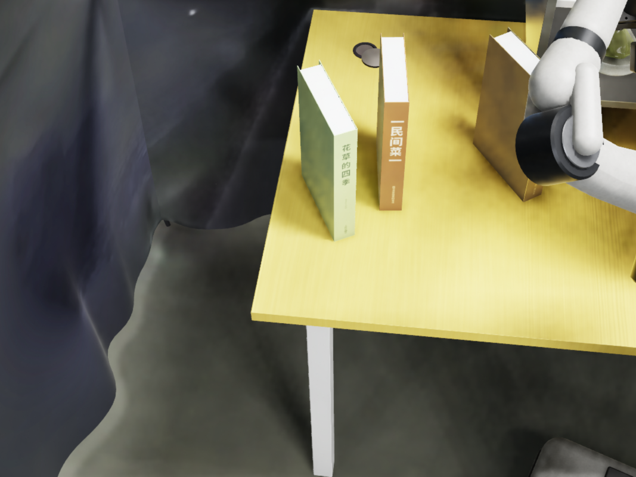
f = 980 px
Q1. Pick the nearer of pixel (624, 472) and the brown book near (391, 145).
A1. brown book near (391, 145)

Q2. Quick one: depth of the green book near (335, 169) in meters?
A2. 1.58

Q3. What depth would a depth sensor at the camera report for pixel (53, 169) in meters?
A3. 1.96

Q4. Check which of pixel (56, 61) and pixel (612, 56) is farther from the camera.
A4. pixel (56, 61)

